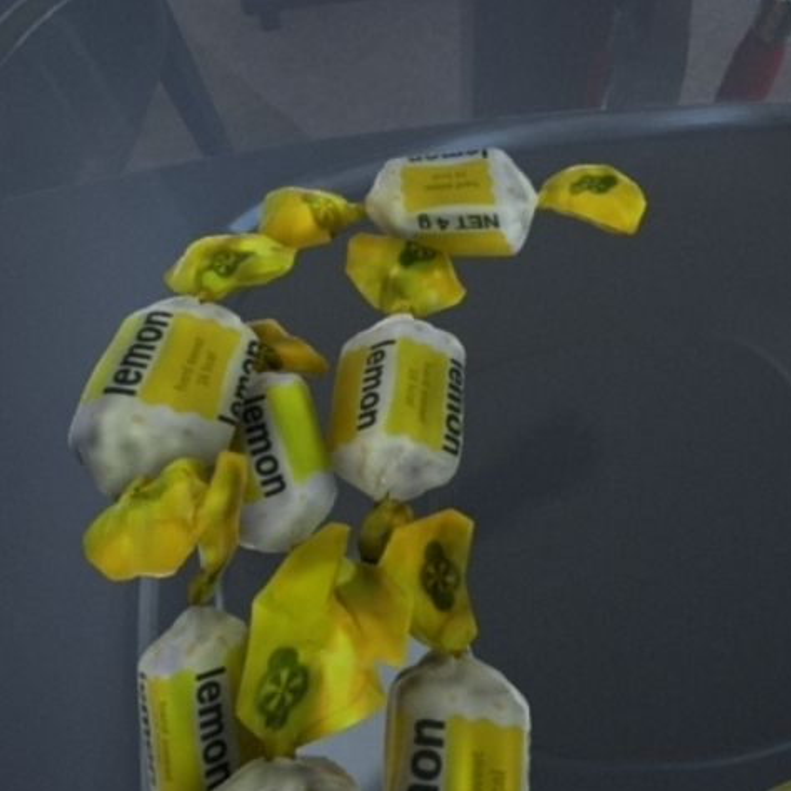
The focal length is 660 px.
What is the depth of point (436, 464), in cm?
8.1
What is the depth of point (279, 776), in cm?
6.4
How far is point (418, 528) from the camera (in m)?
0.080
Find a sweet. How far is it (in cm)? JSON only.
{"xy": [294, 691], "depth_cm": 6.6}
